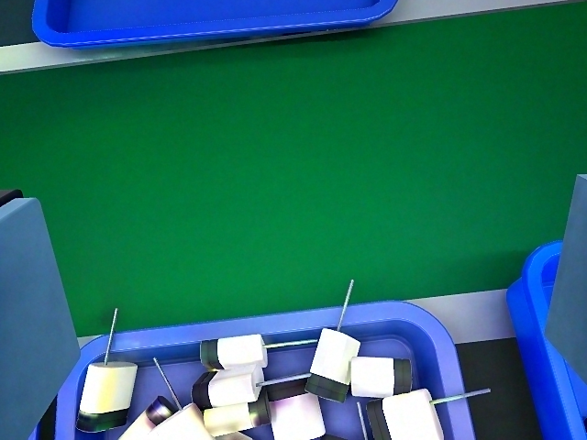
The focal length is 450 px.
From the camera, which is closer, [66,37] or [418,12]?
[66,37]

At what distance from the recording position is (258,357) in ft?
1.157

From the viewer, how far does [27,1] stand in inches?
21.19

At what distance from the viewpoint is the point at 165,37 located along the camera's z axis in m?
0.465

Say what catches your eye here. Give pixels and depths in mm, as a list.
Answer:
- white cap (333,373): 335 mm

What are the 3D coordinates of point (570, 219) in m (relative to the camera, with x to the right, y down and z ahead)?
(0.041, 0.000, 0.066)

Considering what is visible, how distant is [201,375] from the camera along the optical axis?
383 millimetres

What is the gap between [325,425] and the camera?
364 mm

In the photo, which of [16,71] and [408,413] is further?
[16,71]

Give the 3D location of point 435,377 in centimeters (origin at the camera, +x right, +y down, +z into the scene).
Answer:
(11.0, 12.2, 34.8)

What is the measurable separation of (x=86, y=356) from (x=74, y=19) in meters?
0.389

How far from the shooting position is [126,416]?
0.366 meters

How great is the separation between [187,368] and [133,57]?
1.138 feet

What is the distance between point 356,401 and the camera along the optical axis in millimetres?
369

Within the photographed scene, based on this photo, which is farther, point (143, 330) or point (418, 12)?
point (418, 12)

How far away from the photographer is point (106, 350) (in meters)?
0.359

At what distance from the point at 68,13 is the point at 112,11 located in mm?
50

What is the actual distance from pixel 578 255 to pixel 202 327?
0.330 metres
